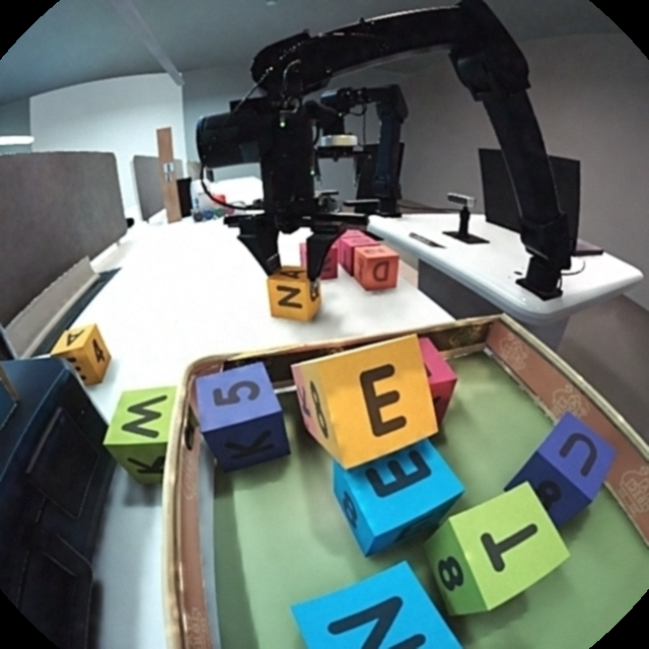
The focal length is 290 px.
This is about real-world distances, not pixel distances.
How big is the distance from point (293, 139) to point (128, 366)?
293 mm

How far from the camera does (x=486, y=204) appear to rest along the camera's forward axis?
82.8 centimetres

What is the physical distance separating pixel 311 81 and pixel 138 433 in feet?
1.04

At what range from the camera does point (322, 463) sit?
0.18 metres

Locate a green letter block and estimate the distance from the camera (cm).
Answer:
(135, 435), 13.9 cm

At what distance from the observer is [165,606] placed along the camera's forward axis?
6.2cm

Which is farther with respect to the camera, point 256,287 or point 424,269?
point 424,269

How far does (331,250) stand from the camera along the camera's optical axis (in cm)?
41.7

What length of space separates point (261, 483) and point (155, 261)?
23.87 inches

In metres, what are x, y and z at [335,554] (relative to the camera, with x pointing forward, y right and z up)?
(0.125, 0.006, -0.128)

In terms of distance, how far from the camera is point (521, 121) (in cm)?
22.7

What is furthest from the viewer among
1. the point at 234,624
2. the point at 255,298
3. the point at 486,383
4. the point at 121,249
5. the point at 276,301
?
the point at 121,249

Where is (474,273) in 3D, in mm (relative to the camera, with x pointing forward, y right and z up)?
(472, 272, 93)

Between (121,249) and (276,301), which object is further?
(121,249)

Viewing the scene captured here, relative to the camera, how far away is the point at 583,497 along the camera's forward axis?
8.9 centimetres

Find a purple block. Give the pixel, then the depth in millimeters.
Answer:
(228, 412), 158 millimeters

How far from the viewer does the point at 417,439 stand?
122 mm

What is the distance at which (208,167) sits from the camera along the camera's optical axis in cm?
24.6

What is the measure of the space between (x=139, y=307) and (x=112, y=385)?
18.5 cm

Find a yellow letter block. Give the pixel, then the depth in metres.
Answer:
(298, 305), 0.324 metres
